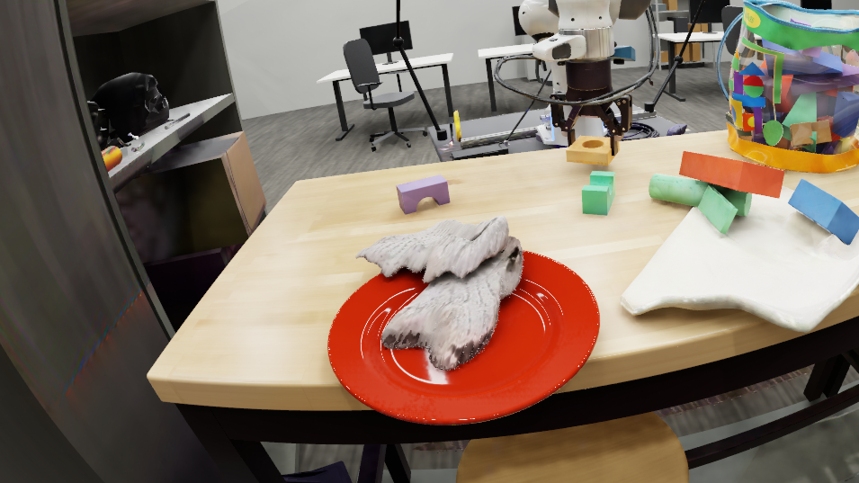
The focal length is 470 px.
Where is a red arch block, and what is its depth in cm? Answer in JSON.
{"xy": [699, 170], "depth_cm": 59.5}
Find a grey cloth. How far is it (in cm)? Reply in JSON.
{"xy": [452, 266], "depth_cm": 47.6}
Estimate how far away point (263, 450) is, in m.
0.52
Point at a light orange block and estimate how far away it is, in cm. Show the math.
Pixel: (602, 149)
Opposite edges: (567, 148), (611, 151)
Span in the image = sqrt((611 - 567)^2 + (151 - 148)^2) = 44 px
Real span ≈ 7.6 cm
Distance = focal length * real span / span in the image = 470 * 7.6 / 44 = 81.2 cm
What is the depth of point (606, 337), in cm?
41.0
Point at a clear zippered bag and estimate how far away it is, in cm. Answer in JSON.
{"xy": [823, 74], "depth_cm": 64.2}
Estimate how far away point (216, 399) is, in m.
0.40
